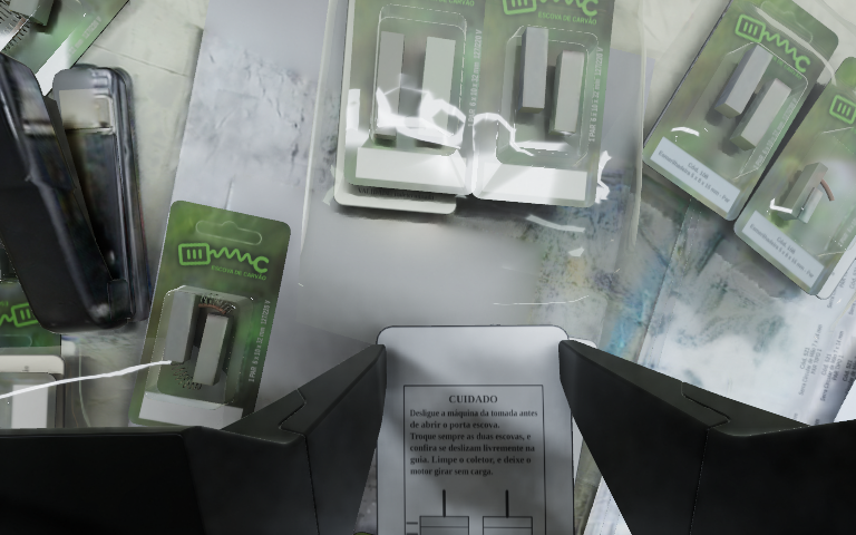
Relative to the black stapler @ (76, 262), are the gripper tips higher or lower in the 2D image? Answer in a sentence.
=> The gripper tips are lower in the 2D image.
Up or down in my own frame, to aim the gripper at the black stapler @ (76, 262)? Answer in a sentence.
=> It's up in the gripper's frame.
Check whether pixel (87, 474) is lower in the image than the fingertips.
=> Yes.
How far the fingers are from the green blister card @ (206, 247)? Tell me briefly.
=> Close to 13.6 cm.
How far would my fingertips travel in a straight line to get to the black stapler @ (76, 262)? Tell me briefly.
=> Approximately 15.3 cm.
